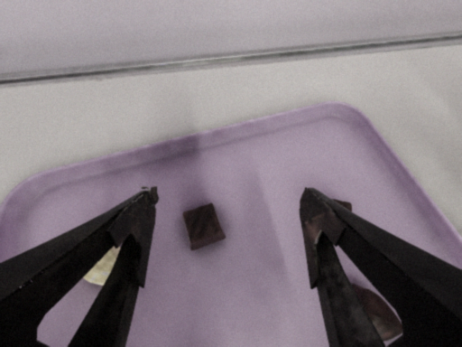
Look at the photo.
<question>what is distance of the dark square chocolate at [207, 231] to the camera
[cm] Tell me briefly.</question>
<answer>14.2 cm from the camera.</answer>
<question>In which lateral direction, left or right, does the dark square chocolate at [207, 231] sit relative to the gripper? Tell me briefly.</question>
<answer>Easy: left.</answer>
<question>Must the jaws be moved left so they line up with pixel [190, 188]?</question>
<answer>yes</answer>
